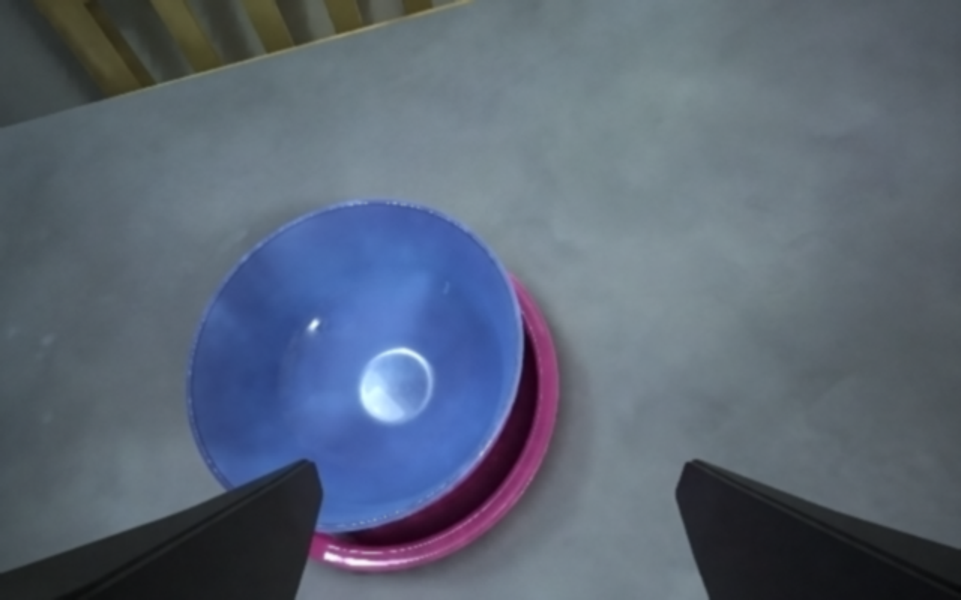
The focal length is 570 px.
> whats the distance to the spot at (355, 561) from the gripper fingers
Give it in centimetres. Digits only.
18.0
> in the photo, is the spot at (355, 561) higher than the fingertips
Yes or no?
no
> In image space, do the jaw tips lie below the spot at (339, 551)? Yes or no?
no
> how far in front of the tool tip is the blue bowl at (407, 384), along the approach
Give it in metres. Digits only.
0.143
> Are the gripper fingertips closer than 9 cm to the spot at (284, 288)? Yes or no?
no
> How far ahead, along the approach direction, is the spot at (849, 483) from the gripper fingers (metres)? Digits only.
0.086
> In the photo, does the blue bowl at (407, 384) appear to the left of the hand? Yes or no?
yes
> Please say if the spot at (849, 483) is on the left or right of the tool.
right
